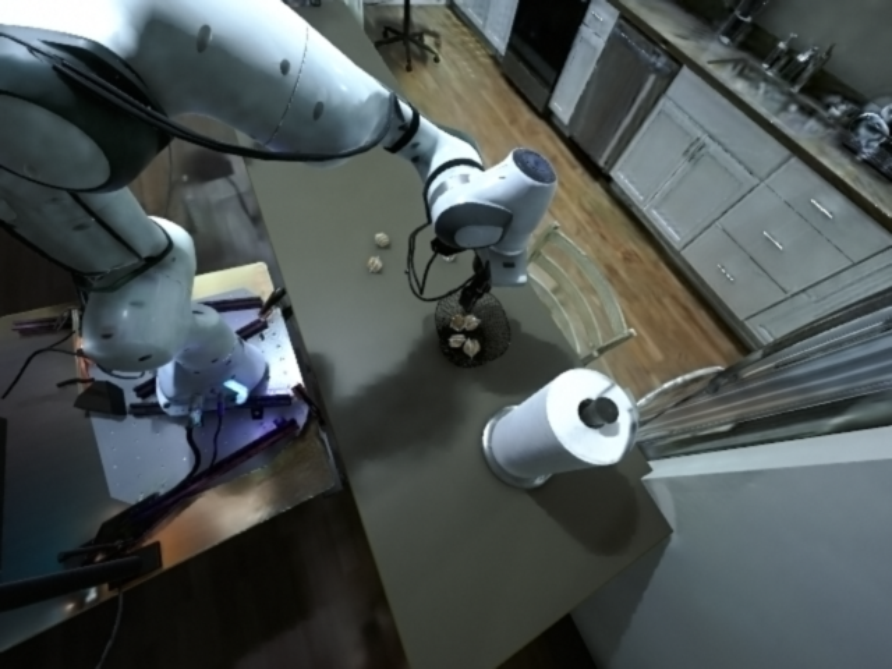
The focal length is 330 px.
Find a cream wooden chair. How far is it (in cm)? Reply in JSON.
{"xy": [616, 311], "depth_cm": 96.9}
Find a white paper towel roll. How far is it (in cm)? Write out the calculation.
Location: (549, 428)
Opposite edges: (556, 377), (572, 470)
Apparent span = √((572 − 556)² + (470 − 377)²) = 94 px
Real span ≈ 14.3 cm
Distance from the camera = focal length × real span / apparent span = 330 × 14.3 / 94 = 50.2 cm
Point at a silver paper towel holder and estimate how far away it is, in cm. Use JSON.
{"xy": [491, 459], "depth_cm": 70.8}
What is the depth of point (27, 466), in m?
0.68
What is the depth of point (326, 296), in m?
0.84
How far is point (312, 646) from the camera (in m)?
1.22
